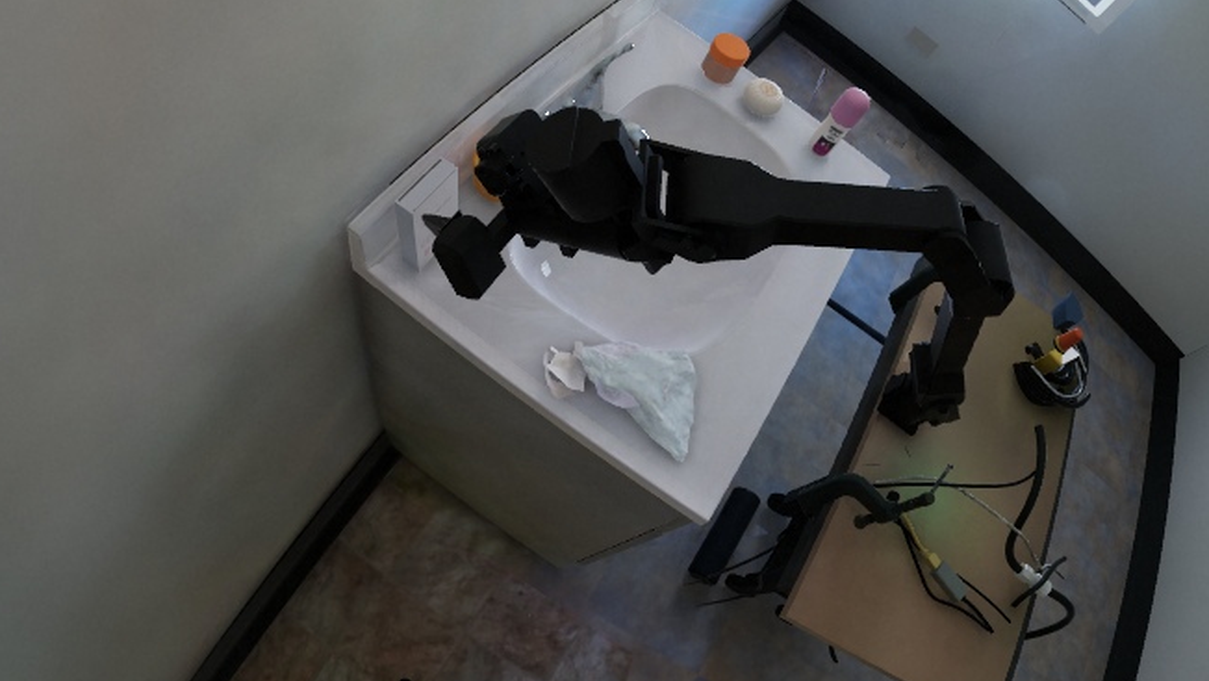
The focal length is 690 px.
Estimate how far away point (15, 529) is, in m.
0.32
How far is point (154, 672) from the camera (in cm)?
73.4
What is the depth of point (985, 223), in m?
0.55
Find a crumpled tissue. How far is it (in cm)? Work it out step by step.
Location: (672, 386)
Opposite edges: (549, 387), (693, 406)
Apparent size = sqrt((693 - 549)^2 + (406 - 387)^2) = 145 px
True size ≈ 15.2 cm
Depth = focal length * true size / apparent size = 690 * 15.2 / 145 = 72.3 cm
